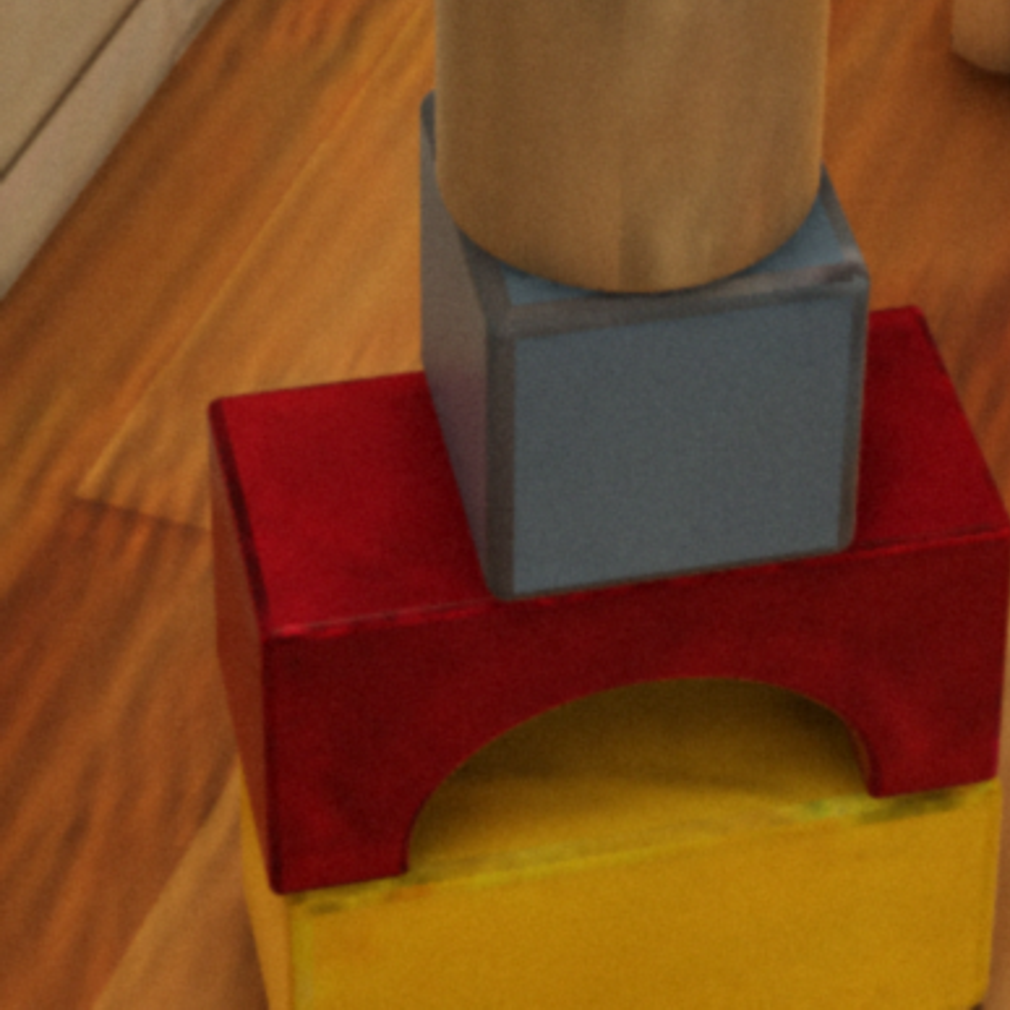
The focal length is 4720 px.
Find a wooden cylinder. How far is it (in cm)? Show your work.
Position in the image: (546, 56)
Opposite edges: (436, 49), (827, 49)
Apparent size = 827 - 436 = 391 px
Actual size: about 2.9 cm
Depth = focal length * actual size / apparent size = 4720 * 2.9 / 391 = 35.0 cm
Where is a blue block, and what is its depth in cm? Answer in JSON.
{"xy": [591, 387], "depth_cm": 35.3}
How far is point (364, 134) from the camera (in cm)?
50.5
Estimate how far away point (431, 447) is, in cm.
37.9
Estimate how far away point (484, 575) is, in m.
0.36
